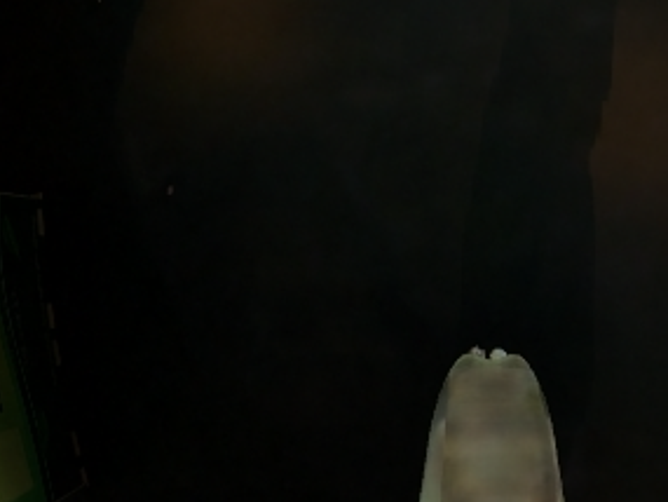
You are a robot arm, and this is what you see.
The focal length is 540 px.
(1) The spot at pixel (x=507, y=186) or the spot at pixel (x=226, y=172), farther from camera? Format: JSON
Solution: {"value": "spot at pixel (x=226, y=172)"}
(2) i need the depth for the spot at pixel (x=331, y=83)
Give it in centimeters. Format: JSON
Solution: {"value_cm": 16.1}
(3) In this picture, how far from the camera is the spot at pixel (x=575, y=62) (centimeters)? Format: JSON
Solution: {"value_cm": 14.1}
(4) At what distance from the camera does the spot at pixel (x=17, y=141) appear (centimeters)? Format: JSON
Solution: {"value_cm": 19.9}
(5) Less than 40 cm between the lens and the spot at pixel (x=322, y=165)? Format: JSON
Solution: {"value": true}
